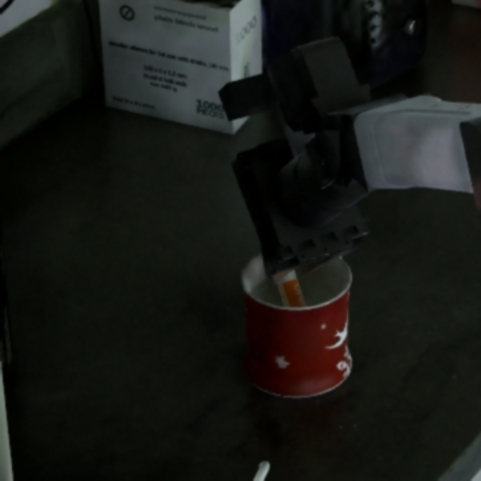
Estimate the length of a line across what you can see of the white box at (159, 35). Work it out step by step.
Actual size ≈ 16.3 cm
Edge pixels: (101, 23), (261, 58)
Size in pixels = sqrt((261 - 101)^2 + (58 - 23)^2) = 164 px
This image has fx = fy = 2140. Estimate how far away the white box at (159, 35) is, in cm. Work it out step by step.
Distance = focal length * actual size / size in pixels = 2140 * 16.3 / 164 = 212.7 cm
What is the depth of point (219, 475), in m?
1.709
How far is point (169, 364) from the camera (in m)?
1.827
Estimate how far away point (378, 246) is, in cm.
198.4
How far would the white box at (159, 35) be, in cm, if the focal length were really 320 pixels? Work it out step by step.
Distance = focal length * actual size / size in pixels = 320 * 16.3 / 164 = 31.8 cm
